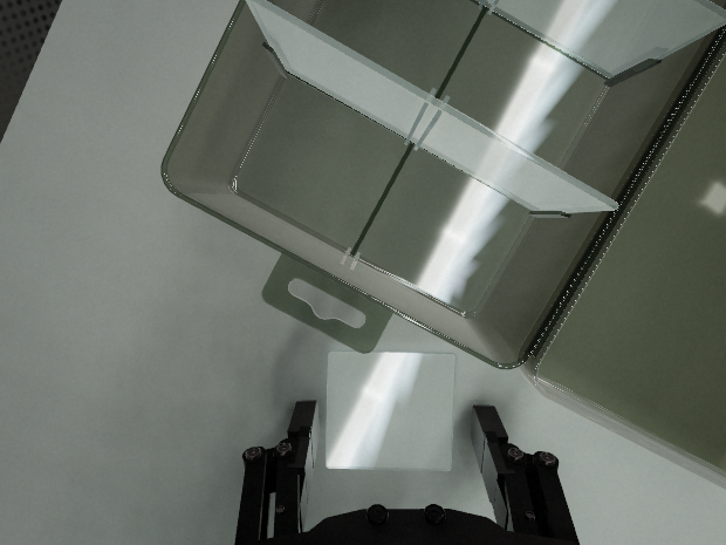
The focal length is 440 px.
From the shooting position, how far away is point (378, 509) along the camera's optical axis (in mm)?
121

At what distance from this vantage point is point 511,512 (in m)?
0.126

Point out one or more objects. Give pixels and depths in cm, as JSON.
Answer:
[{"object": "short clear divider", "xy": [408, 423], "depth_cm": 17.6}, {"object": "long clear divider", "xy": [379, 106], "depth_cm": 13.9}]

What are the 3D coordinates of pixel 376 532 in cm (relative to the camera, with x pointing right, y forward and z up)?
(0.4, 11.6, -6.8)

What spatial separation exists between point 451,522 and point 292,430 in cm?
6.2

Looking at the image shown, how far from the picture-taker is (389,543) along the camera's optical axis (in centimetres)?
11.3

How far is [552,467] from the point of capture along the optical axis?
141 millimetres

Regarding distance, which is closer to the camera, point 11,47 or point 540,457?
point 540,457

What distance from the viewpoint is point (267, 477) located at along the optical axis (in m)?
0.146

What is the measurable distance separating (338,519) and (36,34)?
0.243m

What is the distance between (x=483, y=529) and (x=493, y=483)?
3.0cm

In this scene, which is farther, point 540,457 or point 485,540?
point 540,457

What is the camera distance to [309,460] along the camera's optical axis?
15.0 centimetres

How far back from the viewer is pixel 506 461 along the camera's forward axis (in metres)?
0.144

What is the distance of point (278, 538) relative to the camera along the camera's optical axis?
0.377 ft

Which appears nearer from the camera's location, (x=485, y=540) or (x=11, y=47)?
(x=485, y=540)

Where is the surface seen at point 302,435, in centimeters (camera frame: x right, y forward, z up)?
(-2.1, 15.3, -5.6)
